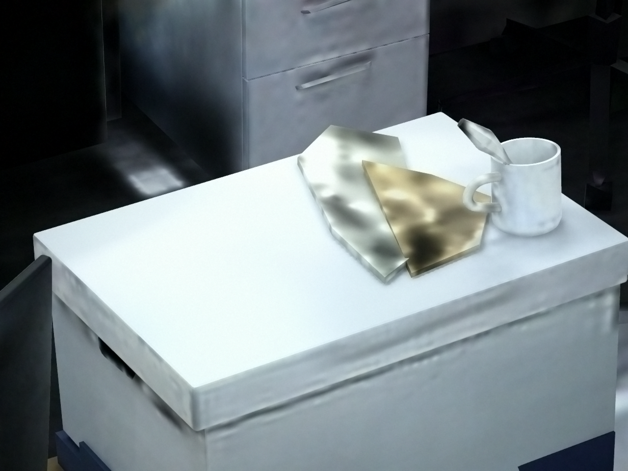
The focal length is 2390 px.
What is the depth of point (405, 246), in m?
2.373
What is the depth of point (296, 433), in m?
2.272
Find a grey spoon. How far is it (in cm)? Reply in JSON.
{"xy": [484, 143], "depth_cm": 234.6}
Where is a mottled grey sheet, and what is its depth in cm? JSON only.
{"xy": [358, 205], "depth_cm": 244.9}
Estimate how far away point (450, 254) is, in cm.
236.2
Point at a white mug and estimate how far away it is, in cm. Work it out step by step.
Location: (533, 175)
Endpoints: (512, 139), (512, 235)
Apparent size = 235 − 139 = 96 px
True size ≈ 9.9 cm
Distance = focal length × true size / apparent size = 2390 × 9.9 / 96 = 246.5 cm
